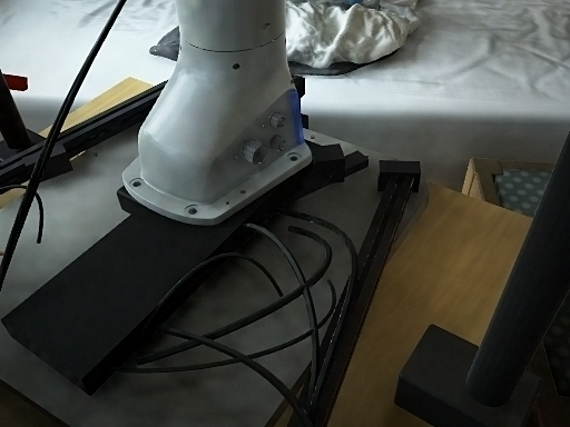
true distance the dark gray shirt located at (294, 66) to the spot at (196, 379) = 69.3 cm
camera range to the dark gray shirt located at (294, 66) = 104.6 cm
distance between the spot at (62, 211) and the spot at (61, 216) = 0.8 cm
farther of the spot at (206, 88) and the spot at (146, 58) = The spot at (146, 58)
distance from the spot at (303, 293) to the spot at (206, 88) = 22.5 cm
